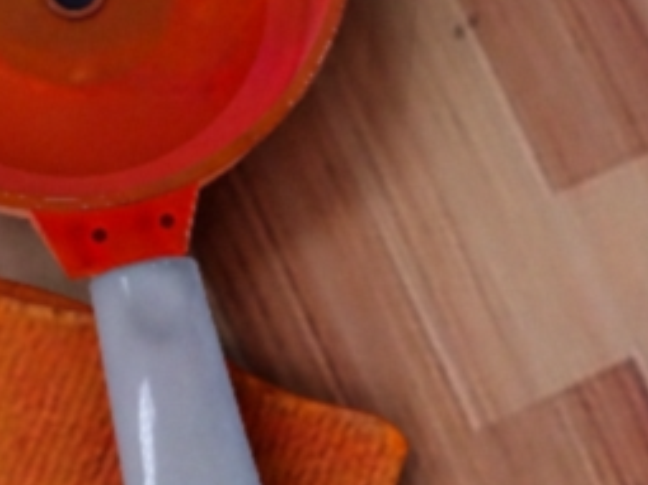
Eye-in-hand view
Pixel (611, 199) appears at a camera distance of 30.6 centimeters.
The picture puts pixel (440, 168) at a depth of 30.5 centimeters.
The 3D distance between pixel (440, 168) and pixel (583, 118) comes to 2.7 centimeters.
